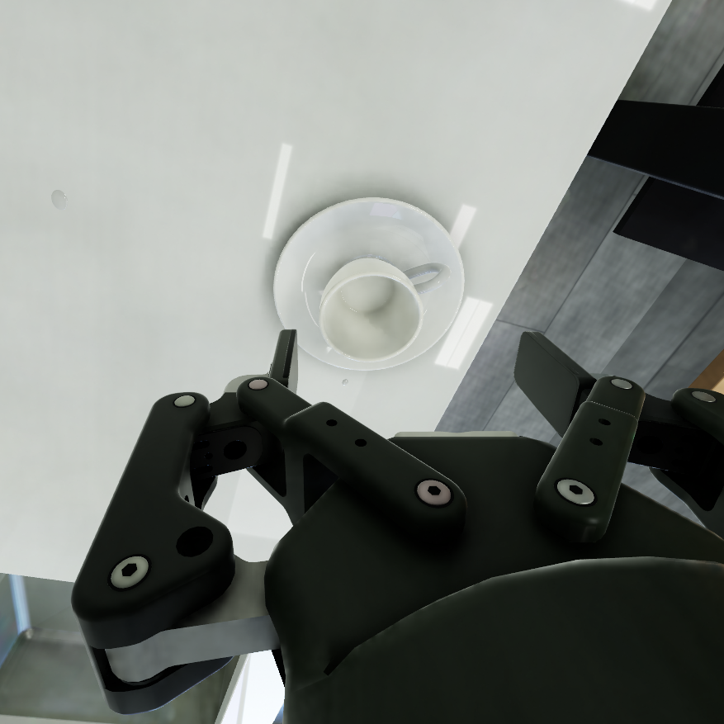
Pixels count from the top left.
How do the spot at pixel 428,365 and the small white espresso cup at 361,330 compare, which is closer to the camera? the small white espresso cup at 361,330
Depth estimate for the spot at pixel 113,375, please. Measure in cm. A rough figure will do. around 33 centimeters
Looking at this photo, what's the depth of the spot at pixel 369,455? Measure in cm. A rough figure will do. around 9 centimeters
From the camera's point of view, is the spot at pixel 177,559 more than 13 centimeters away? no
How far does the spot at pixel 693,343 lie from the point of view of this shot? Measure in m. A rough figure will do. around 1.50 meters
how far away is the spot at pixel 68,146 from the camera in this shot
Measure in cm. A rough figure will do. around 23 centimeters
